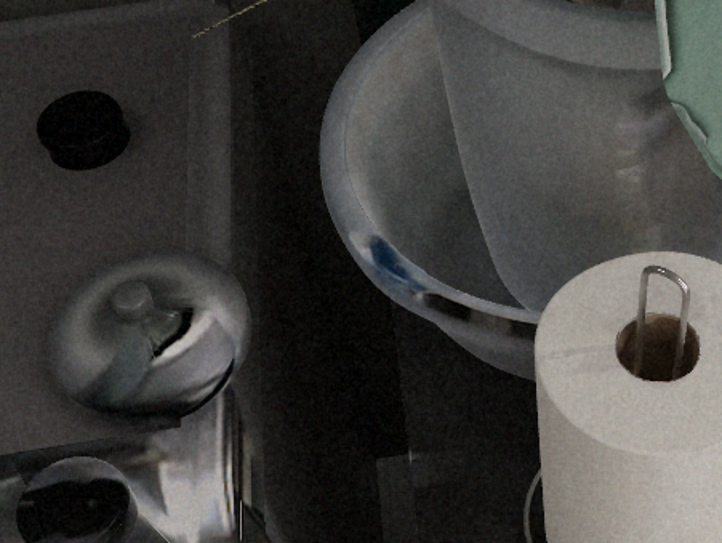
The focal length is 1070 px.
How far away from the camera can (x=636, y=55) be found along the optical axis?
508mm

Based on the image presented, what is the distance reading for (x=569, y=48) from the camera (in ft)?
1.704

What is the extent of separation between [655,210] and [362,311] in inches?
36.67

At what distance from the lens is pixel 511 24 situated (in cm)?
53.2

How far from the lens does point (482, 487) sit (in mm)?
720

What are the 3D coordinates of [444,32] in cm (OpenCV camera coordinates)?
(4.9, -13.4, 62.4)

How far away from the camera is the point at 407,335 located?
81.3 centimetres

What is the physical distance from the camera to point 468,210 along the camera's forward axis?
2.883 feet

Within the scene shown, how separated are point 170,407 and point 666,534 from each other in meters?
0.370

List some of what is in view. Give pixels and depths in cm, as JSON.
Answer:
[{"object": "round grey cover", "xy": [127, 343], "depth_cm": 78.5}]

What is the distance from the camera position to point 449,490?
0.723 meters

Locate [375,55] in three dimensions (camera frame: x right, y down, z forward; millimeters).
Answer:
(13, -155, 805)

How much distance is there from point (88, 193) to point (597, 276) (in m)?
0.533

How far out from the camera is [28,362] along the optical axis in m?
0.847
